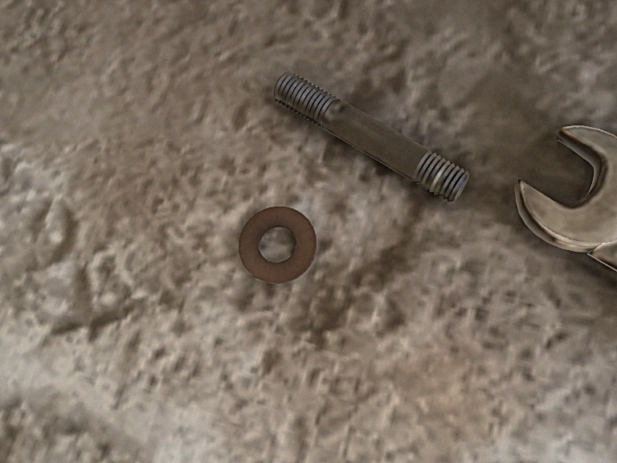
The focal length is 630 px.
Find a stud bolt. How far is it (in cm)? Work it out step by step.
Pixel: (429, 171)
Edges: (277, 80), (462, 189)
Apparent size = sqrt((462 - 277)^2 + (189 - 80)^2) = 215 px
Physical size ≈ 6.4 cm
Depth = focal length * physical size / apparent size = 630 * 6.4 / 215 = 18.8 cm
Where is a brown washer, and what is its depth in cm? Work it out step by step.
Pixel: (284, 273)
Edges: (238, 245), (317, 245)
Apparent size = 317 - 238 = 79 px
Physical size ≈ 2.3 cm
Depth = focal length * physical size / apparent size = 630 * 2.3 / 79 = 18.3 cm
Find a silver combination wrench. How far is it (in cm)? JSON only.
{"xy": [598, 222], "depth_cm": 16.7}
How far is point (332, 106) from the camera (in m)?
0.184
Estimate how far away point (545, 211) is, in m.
0.169
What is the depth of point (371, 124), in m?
0.181
